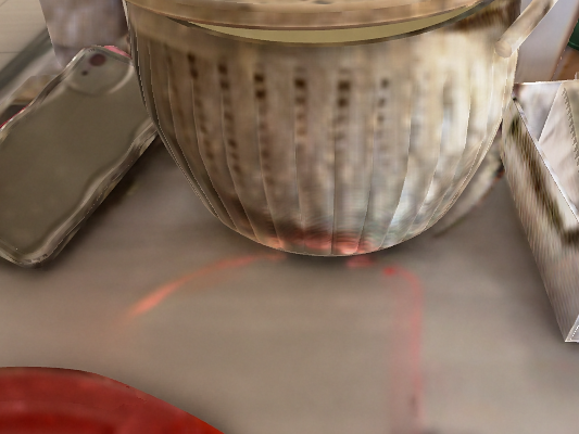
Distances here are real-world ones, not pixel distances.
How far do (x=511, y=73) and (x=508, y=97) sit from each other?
13 millimetres

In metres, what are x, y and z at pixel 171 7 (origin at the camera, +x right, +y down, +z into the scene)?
(-0.039, -0.069, 0.163)

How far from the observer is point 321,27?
15.5 centimetres

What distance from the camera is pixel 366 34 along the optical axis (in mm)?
337

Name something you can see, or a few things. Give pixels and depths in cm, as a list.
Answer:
- phone case (90, 101): 34.2 cm

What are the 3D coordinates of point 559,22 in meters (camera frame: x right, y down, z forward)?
(0.183, -0.132, 0.342)

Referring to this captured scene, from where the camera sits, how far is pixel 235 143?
199 mm

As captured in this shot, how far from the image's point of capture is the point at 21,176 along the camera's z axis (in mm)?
291

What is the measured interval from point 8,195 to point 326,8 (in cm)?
21.9

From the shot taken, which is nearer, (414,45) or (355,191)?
(414,45)

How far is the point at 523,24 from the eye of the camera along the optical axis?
0.180 m

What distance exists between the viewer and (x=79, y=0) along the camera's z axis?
1.320 feet

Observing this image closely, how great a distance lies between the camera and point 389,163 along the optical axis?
0.196 meters

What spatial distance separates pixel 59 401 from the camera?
202 mm

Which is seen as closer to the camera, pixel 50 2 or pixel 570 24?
pixel 570 24

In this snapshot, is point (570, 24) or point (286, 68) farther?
point (570, 24)

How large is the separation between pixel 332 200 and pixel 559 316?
119mm

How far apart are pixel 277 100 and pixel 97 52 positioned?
0.254 m
